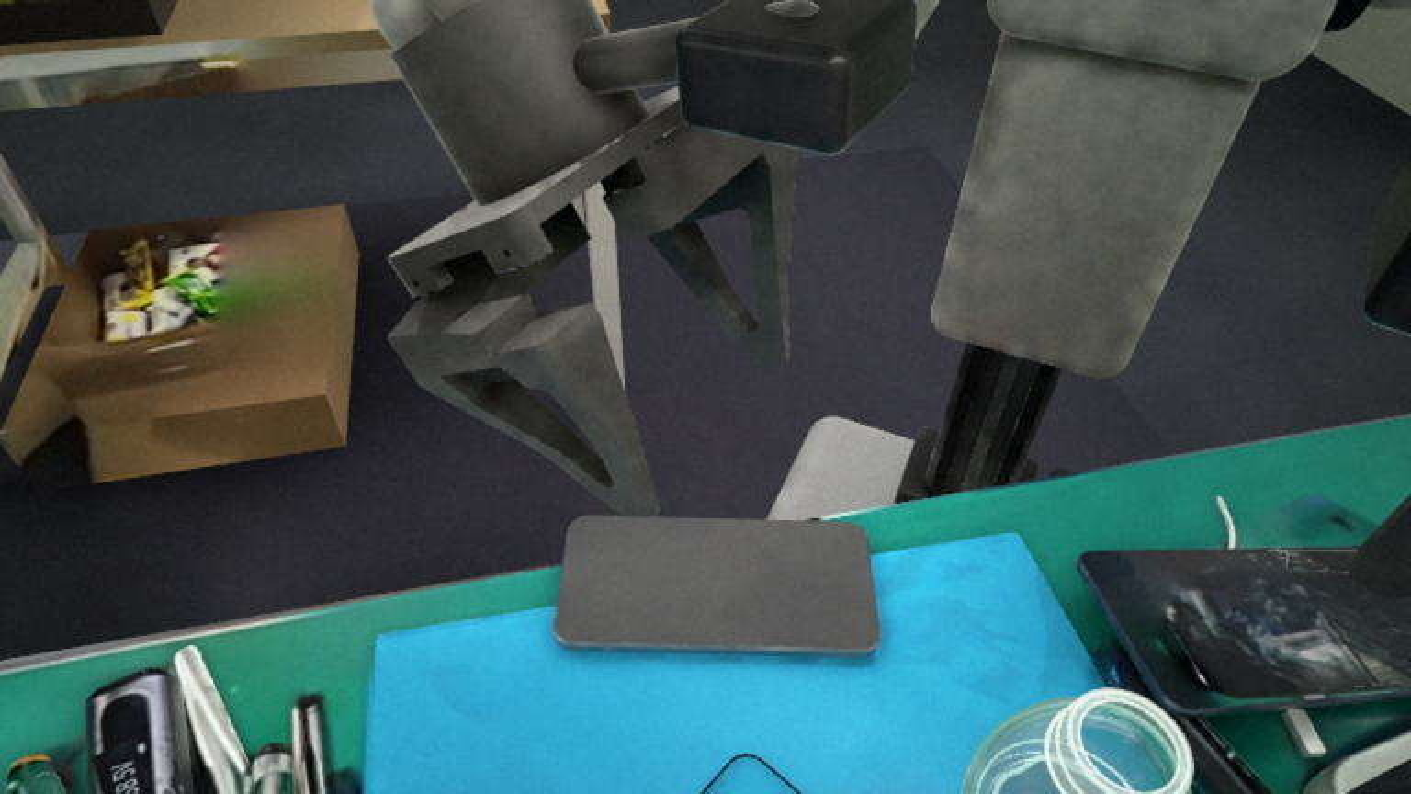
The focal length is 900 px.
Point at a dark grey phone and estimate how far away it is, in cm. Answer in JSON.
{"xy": [783, 567], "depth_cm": 43.6}
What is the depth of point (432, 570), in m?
1.370
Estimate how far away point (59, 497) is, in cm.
145.5
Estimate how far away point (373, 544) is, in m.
1.401
